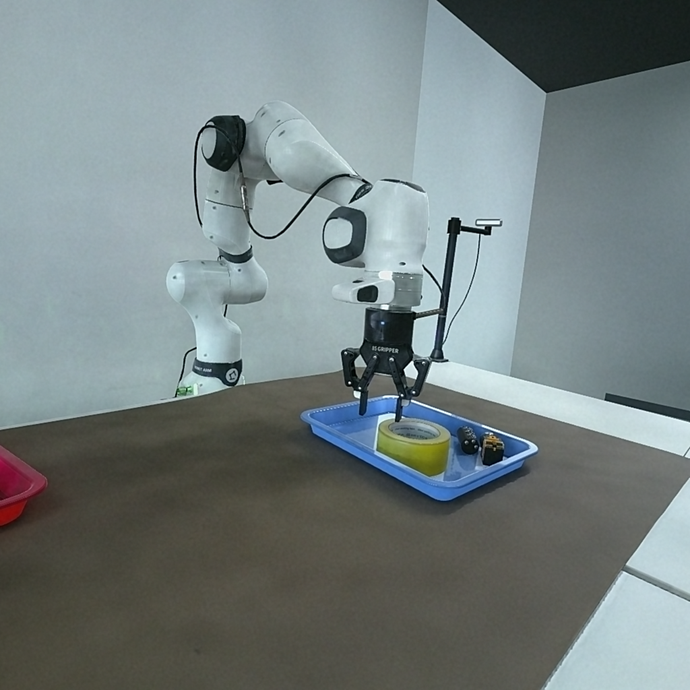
Checking: how far is point (x=304, y=647) from my camera right now? Give it in inches.
From the look of it, point (x=304, y=647) is 13.7in from the camera.
What's the camera's distance to point (x=594, y=609)? Give it in inches.
Point (x=594, y=609) is at a depth of 15.8in.
Checking: how far is point (x=1, y=93) from my camera right now? Give it in inches.
From where the picture was taken, point (x=1, y=93) is about 42.9in away.
Along the viewing direction, how far away is point (x=366, y=517)? Give it in inches.
In this image, the depth of point (x=366, y=517) is roughly 21.2in.
